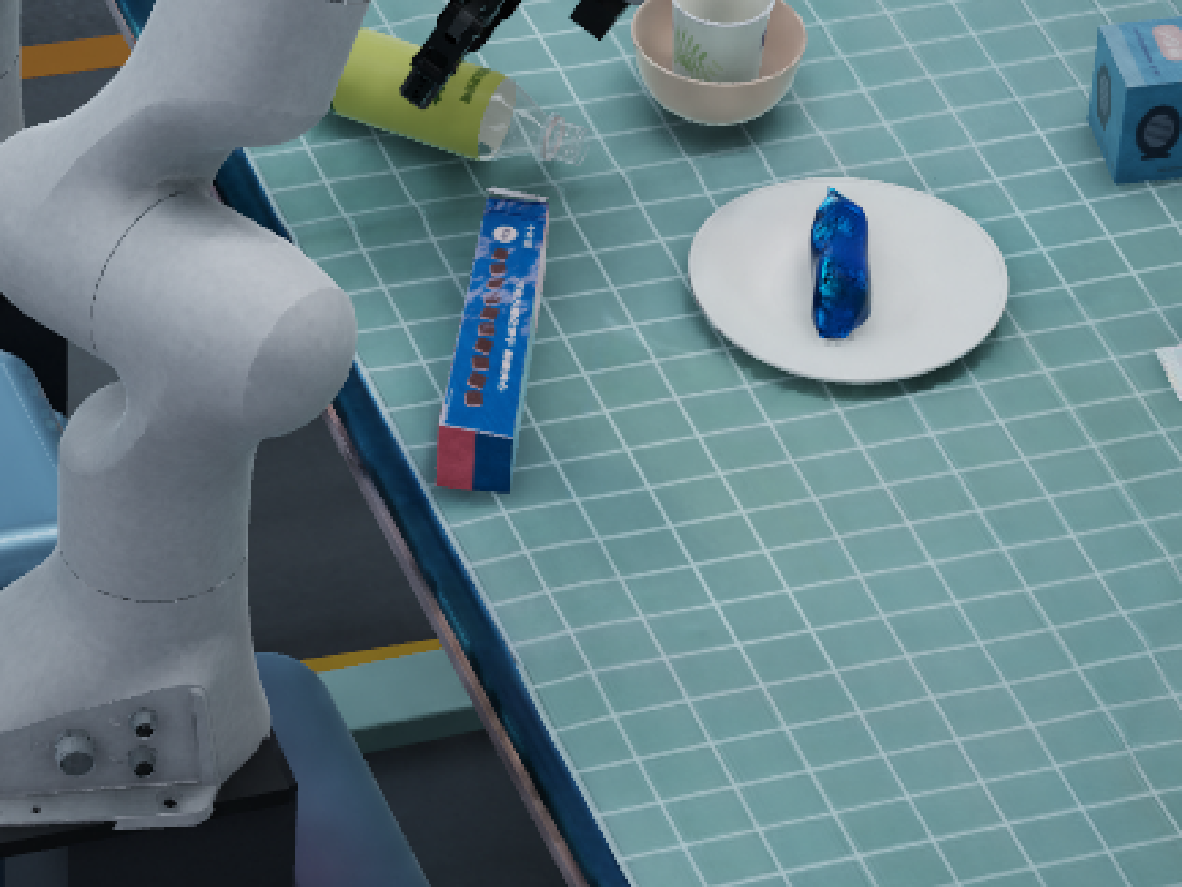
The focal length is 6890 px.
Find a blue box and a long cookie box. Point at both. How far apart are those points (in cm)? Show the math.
Blue box: at (1161, 75), depth ~ 449.1 cm
Long cookie box: at (500, 339), depth ~ 429.5 cm
Offset in the image plane ~ 46.6 cm
Depth offset = 449.1 - 429.5 = 19.6 cm
Distance = sqrt(offset in the image plane**2 + depth offset**2) = sqrt(46.6**2 + 19.6**2) = 50.6 cm
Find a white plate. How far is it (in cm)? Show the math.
Pixel: (943, 246)
Opposite edges: (691, 281), (1007, 281)
Apparent size = 1007 - 691 = 316 px
Physical size ~ 20.3 cm
Depth = focal length * physical size / apparent size = 6890 * 20.3 / 316 = 442.6 cm
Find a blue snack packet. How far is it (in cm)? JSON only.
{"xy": [836, 274], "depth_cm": 438.4}
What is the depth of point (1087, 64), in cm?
463.3
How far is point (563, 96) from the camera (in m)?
4.58
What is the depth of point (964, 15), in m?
4.67
